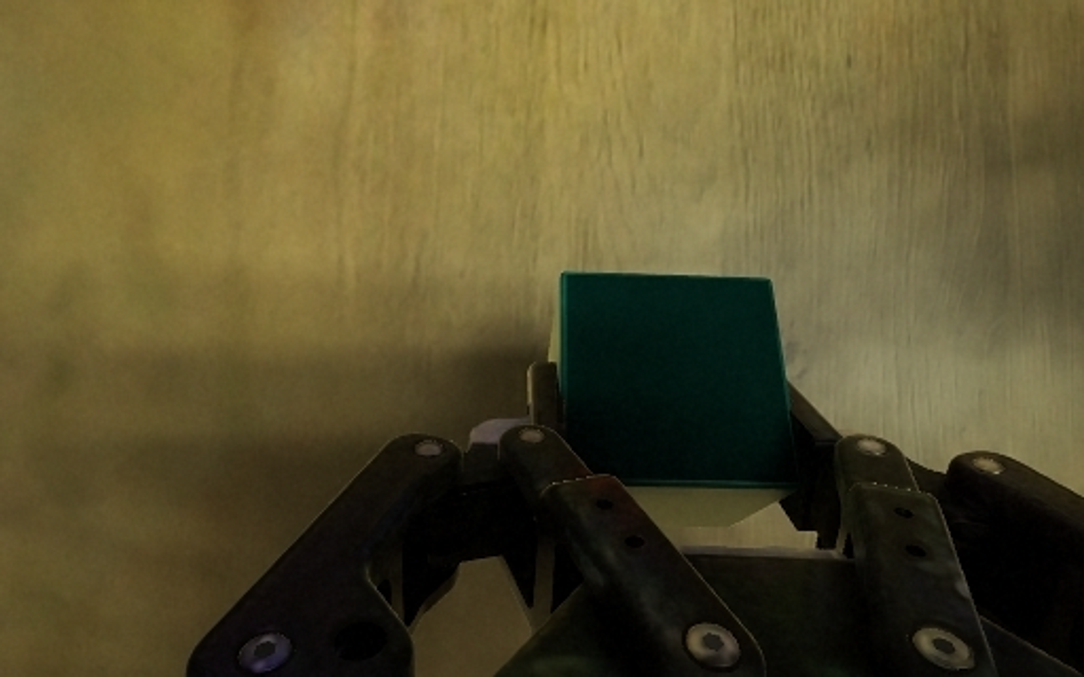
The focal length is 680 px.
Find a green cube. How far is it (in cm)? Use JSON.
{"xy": [661, 352], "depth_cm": 15.2}
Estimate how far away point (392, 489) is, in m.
0.106
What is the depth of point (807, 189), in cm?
25.2
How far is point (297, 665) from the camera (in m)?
0.073
